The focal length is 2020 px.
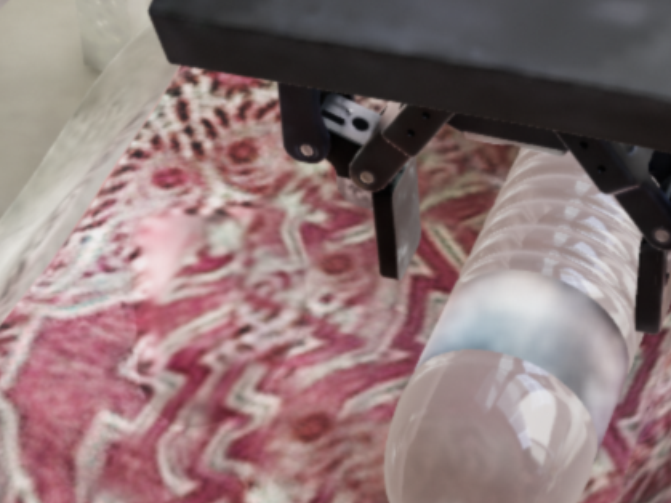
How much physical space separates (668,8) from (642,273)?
165 millimetres

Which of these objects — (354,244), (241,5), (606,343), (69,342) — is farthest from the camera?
(354,244)

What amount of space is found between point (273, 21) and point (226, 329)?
22.9cm

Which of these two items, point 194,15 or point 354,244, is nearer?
point 194,15

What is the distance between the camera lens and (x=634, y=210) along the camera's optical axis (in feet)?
1.86

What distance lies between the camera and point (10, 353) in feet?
2.13

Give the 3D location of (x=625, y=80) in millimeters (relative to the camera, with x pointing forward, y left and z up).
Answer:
(427, -61, 36)

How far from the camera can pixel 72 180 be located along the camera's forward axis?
0.78 metres

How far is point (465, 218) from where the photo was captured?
28.31 inches

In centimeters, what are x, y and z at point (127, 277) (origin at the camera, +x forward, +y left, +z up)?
(68.8, 7.1, -0.9)

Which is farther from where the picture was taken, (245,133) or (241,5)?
(245,133)

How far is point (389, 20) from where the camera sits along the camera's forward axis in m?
0.45

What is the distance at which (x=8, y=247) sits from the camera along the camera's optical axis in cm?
75.9

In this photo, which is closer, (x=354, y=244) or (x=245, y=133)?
(x=354, y=244)

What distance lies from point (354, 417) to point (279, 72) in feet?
0.64

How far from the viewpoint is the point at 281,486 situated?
24.53 inches

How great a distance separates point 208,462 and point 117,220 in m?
0.11

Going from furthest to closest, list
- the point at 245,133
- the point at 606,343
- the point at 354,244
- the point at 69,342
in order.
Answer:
1. the point at 245,133
2. the point at 354,244
3. the point at 69,342
4. the point at 606,343

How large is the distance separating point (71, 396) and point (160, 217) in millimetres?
94

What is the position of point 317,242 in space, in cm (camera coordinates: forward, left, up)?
(70.5, 0.6, 0.3)

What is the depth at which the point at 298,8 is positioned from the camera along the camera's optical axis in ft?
1.49

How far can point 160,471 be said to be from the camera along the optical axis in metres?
0.63

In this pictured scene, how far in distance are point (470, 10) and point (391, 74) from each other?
2.3cm
